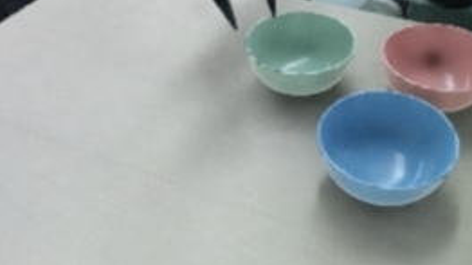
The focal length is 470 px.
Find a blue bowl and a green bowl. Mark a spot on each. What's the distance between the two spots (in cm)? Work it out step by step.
Blue bowl: pixel (372, 145), depth ≈ 50.9 cm
Green bowl: pixel (301, 65), depth ≈ 61.7 cm
Difference across the image ≈ 12.3 cm
Depth difference = 61.7 - 50.9 = 10.8 cm
Straight-line distance = √(difference across the image² + depth difference²) = √(12.3² + 10.8²) = 16.4 cm
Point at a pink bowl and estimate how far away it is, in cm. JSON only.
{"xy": [447, 82], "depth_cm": 58.8}
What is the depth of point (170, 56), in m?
0.644
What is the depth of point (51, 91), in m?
0.595
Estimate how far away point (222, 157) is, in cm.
51.1
